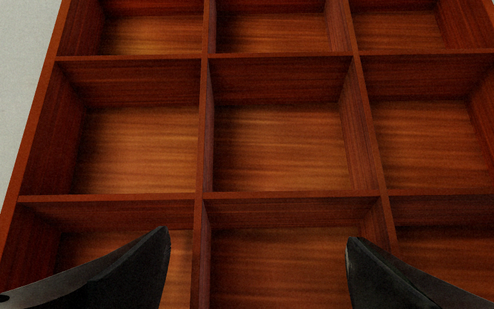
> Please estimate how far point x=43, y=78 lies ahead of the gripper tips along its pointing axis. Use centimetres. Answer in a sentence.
The approach-axis offset between the TCP and point x=43, y=78 is 9.2cm.
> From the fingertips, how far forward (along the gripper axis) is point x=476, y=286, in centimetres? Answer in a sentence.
The forward offset of point x=476, y=286 from the gripper's fingertips along the tool axis is 2.4cm.
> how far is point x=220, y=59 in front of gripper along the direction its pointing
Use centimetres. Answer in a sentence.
The forward offset of point x=220, y=59 from the gripper's fingertips along the tool axis is 11.1cm.
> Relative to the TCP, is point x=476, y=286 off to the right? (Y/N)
Y
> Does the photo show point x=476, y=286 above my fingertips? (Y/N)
N.
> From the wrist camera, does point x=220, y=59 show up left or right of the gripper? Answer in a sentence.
Horizontally, point x=220, y=59 is offset from the gripper to the left.
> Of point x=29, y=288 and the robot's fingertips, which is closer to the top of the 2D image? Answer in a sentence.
The robot's fingertips are nearer the top of the 2D image than point x=29, y=288.
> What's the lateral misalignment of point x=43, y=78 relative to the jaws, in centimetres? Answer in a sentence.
The left-right offset of point x=43, y=78 with respect to the end effector is 11.7cm left.
